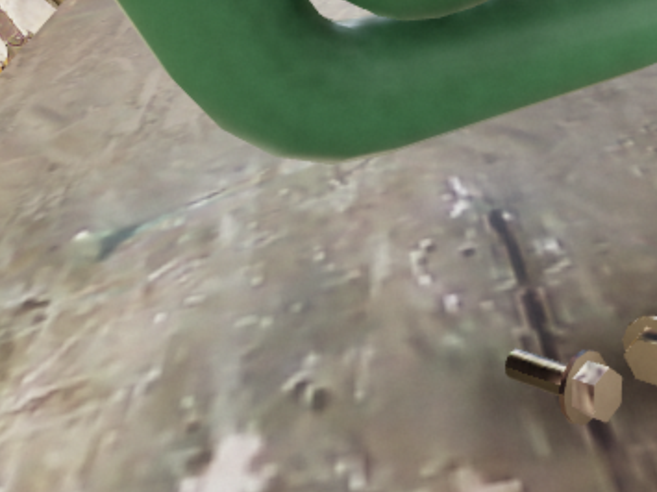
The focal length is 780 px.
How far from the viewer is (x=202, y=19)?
0.411 feet

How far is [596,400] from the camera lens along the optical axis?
121 mm

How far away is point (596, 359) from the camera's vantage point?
127 mm

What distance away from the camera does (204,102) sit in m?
0.140

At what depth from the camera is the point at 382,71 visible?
5.78 inches

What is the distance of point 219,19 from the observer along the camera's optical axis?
12.6 cm

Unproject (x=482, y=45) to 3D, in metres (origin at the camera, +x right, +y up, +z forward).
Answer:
(0.032, 0.042, 0.155)

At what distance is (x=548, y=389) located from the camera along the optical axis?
0.426 feet

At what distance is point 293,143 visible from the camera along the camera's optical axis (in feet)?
0.481

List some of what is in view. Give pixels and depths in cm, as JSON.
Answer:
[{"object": "steel bolt", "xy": [587, 372], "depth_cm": 12.3}]
